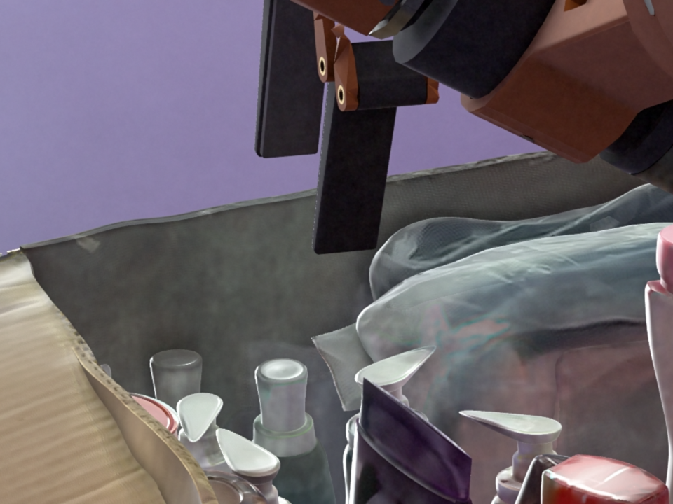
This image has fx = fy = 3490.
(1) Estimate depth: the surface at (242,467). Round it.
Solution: The camera is separated from the surface at (242,467) by 1.2m.
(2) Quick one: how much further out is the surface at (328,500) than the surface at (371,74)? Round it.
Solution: The difference in camera distance, the surface at (328,500) minus the surface at (371,74), is 0.2m.
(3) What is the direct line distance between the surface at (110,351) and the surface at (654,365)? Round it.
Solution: Measured in 3D, the distance from the surface at (110,351) to the surface at (654,365) is 0.2m.
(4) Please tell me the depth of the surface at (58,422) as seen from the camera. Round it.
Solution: Along the camera's viewing axis, the surface at (58,422) is 1.2m out.
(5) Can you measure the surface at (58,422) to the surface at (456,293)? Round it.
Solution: Going straight from the surface at (58,422) to the surface at (456,293) covers 0.2m.
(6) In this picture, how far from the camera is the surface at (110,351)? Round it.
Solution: The image puts the surface at (110,351) at a depth of 1.3m.
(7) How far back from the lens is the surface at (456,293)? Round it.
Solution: The surface at (456,293) has a depth from the camera of 1.3m.
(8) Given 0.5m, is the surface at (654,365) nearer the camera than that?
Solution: no
